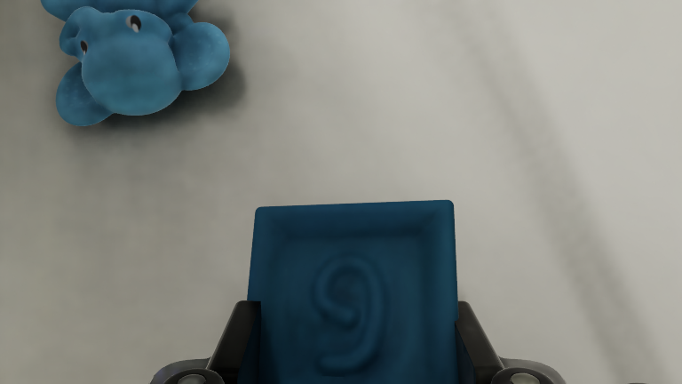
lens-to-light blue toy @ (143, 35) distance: 22cm
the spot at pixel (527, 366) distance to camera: 12cm
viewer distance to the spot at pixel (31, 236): 23cm
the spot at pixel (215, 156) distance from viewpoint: 24cm
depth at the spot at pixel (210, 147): 24cm
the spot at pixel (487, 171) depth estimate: 24cm
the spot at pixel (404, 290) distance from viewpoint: 14cm
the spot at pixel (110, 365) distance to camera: 21cm
